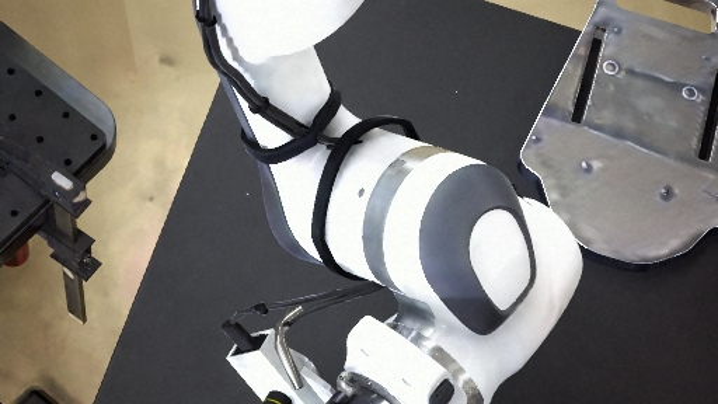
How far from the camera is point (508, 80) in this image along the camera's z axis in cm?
148.6

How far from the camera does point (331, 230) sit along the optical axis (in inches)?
43.58

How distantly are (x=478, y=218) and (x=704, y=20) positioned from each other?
4.752ft

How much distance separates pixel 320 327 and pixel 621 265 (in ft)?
0.825

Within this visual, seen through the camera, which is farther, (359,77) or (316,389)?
(359,77)

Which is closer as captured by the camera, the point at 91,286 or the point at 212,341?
the point at 212,341

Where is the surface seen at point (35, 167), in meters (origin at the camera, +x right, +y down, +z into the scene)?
(-0.248, -0.026, 1.336)

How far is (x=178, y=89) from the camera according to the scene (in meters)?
2.286

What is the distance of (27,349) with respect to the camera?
210.8cm

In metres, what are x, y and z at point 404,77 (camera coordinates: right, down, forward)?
(0.039, -0.105, 1.477)

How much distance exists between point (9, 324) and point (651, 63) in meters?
0.964

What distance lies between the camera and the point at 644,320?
1402 mm

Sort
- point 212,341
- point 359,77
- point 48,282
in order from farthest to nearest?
point 48,282 > point 359,77 > point 212,341

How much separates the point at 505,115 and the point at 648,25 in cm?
15.3

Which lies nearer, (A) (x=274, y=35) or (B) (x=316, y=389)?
(A) (x=274, y=35)

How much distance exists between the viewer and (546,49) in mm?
1504

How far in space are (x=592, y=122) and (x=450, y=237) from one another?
0.439 metres

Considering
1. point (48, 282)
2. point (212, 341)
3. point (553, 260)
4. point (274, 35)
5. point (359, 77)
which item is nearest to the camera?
point (274, 35)

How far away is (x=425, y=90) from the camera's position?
1.473 metres

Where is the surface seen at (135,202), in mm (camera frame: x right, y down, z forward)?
(-284, 1, 2208)

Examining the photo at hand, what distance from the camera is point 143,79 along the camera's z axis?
7.502ft

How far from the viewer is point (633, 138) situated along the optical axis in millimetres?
1454

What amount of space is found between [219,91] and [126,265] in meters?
0.758
